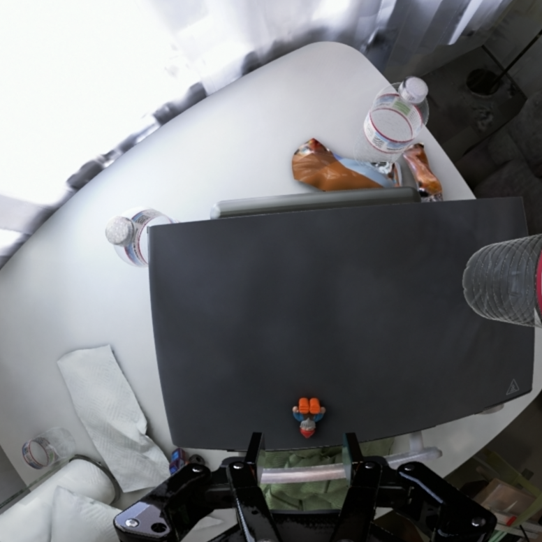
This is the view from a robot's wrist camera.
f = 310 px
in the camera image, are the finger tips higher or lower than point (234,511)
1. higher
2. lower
1.
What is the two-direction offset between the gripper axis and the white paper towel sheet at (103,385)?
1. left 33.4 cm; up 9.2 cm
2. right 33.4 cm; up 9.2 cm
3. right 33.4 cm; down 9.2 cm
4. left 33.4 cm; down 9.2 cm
4.
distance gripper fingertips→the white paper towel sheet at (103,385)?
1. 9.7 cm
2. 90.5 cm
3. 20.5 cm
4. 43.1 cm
4.
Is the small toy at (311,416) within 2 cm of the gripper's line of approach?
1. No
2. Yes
2.
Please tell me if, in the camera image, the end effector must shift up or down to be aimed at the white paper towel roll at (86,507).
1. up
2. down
2.
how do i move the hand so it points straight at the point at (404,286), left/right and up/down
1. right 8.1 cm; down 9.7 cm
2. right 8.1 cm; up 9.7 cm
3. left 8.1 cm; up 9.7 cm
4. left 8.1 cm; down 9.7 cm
2.
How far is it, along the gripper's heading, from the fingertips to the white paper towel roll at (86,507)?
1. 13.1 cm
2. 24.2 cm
1.
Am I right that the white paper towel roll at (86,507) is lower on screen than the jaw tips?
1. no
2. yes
2.
